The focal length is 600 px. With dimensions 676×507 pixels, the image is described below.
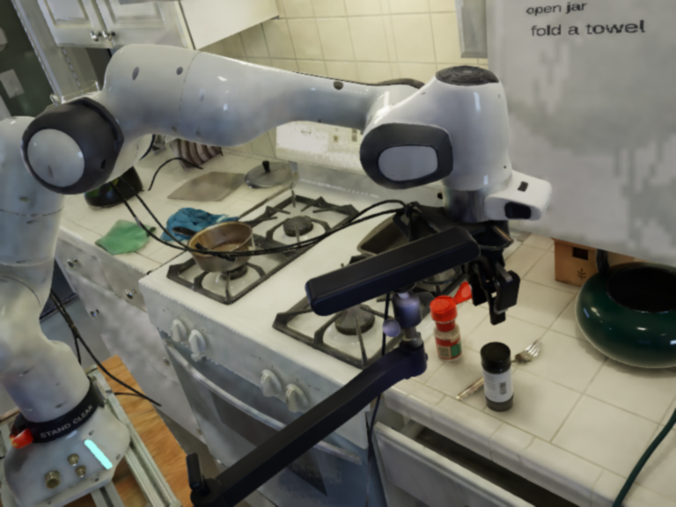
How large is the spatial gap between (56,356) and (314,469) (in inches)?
24.01

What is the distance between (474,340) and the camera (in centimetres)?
107.6

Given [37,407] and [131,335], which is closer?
[37,407]

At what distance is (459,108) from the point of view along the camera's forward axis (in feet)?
2.202

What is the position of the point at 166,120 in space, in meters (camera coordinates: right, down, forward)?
(-0.203, -0.158, 0.714)

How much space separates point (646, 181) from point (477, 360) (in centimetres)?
39.5

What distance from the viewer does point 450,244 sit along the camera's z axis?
584 mm

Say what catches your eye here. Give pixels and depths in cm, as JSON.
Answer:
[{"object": "burner grate", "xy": [296, 334], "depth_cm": 118.8}, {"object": "spice shaker", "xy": [452, 339], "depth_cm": 101.0}]

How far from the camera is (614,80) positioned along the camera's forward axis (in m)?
0.787

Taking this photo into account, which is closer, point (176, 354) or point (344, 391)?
point (344, 391)

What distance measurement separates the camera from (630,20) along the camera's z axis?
740 millimetres

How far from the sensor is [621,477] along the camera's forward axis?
2.627ft

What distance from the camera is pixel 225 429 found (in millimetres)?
1580

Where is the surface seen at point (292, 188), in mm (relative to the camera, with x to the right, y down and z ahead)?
(-137, -196, 1822)

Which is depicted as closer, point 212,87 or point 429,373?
point 212,87

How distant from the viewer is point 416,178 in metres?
0.710

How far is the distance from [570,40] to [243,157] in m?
1.417

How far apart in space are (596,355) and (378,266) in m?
0.588
